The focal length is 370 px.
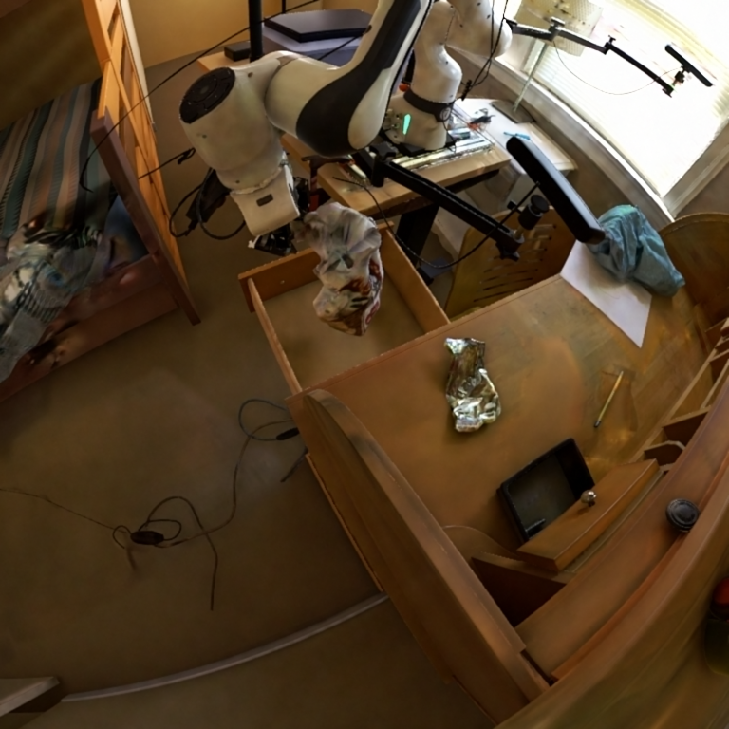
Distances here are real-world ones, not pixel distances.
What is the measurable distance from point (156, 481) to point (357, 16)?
179.1 cm

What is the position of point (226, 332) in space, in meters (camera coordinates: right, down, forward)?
(-0.565, -0.130, 1.423)

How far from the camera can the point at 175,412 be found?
1.28 meters

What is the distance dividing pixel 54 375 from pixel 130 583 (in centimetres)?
96.5

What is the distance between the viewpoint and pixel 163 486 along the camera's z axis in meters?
1.17

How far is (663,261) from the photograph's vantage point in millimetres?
717

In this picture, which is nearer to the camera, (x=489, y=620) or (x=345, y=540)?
(x=489, y=620)

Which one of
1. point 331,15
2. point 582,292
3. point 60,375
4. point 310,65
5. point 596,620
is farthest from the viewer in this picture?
point 60,375

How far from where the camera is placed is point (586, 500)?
0.37 m

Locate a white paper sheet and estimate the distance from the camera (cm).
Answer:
(633, 317), 74.6 cm

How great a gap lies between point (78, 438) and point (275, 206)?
55.86 inches

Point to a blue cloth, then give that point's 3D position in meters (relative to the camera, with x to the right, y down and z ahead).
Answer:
(647, 268), at (0.740, -0.251, 0.732)

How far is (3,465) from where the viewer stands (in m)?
1.05

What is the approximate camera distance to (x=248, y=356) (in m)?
1.40

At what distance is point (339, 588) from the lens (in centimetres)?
112.7

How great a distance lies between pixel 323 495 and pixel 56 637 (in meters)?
1.40

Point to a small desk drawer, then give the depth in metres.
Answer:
(543,548), 0.343 metres

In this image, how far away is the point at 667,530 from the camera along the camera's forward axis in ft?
0.62

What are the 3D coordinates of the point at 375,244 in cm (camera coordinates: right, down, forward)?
(1.8, -19.5, 57.2)

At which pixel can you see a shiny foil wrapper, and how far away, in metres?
(469, 392), 0.614 metres

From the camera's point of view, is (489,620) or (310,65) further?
(310,65)
